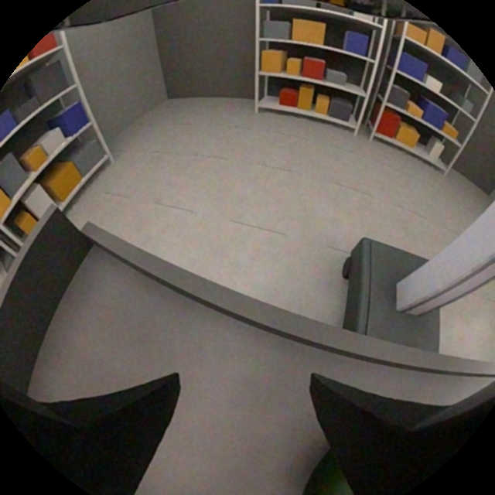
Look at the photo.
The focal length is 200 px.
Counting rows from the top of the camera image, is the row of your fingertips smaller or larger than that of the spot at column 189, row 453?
smaller
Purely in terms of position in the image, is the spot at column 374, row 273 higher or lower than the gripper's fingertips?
higher
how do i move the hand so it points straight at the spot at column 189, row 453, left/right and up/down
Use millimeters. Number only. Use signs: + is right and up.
-46, -104
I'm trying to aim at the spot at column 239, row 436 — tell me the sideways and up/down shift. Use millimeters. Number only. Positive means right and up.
-5, -83
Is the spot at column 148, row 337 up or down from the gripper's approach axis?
down
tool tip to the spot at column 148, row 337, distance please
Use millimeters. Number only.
117
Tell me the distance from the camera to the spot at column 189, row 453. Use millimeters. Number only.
98
